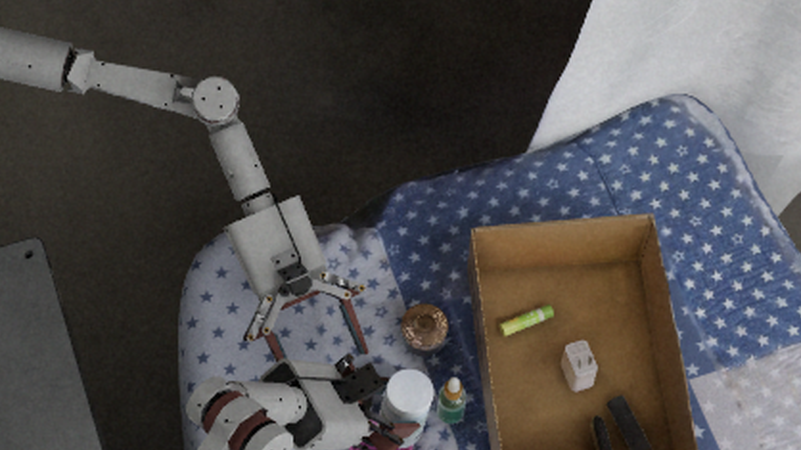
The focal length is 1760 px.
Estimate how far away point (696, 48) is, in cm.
204.7
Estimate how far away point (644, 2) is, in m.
1.822
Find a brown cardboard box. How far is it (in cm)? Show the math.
Position in the image: (619, 278)
Edge pixels: (480, 374), (679, 347)
Apparent size = sqrt((679 - 480)^2 + (374 - 347)^2) = 201 px
True size ≈ 22.0 cm
Distance = focal length * true size / apparent size = 1760 * 22.0 / 201 = 192.6 cm
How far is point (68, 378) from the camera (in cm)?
200.9
